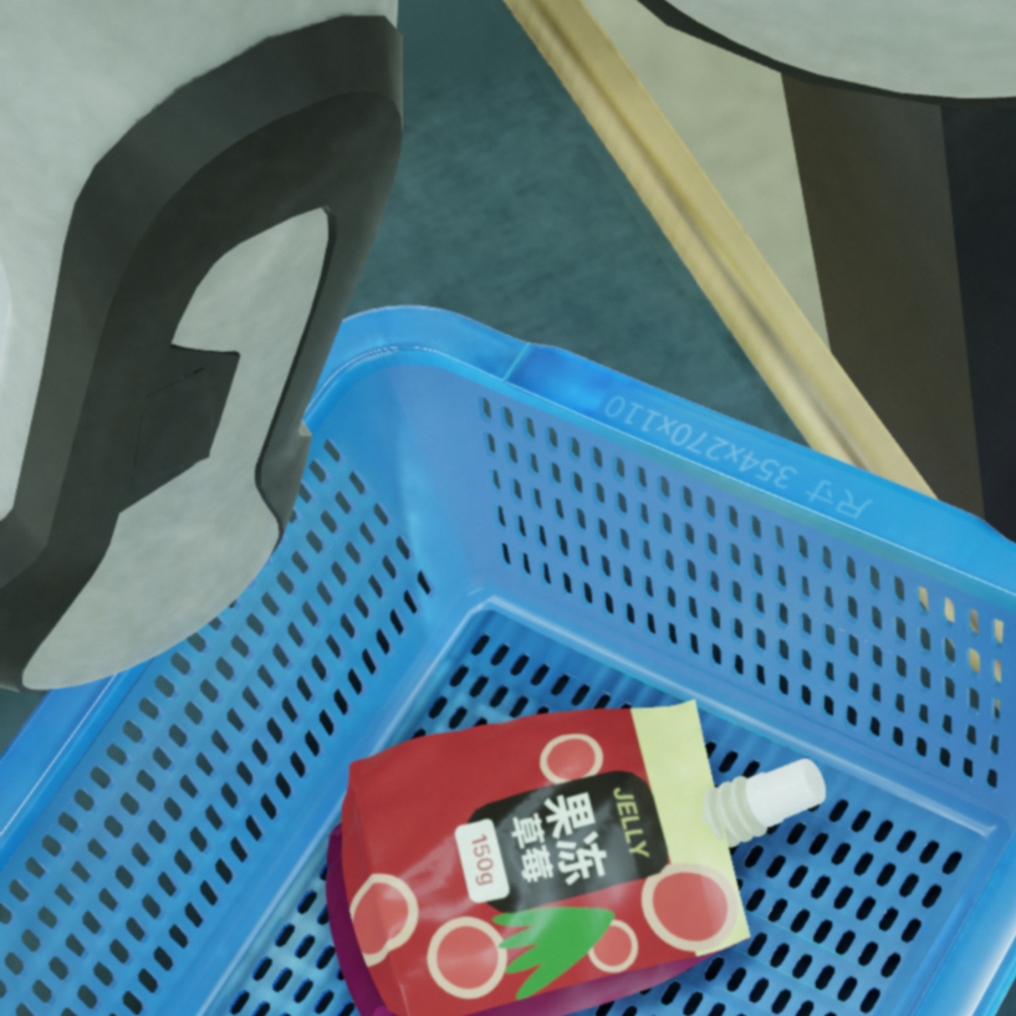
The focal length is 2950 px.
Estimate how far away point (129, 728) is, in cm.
91.8
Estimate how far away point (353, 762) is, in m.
0.86
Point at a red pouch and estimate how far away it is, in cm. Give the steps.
Location: (494, 882)
Edges: (498, 723), (588, 1008)
Size in pixels = sqrt((588 - 498)**2 + (1008 - 723)**2) = 299 px
Actual size ~ 8.7 cm
Depth = focal length * actual size / size in pixels = 2950 * 8.7 / 299 = 85.8 cm
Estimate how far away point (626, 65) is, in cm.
102.2
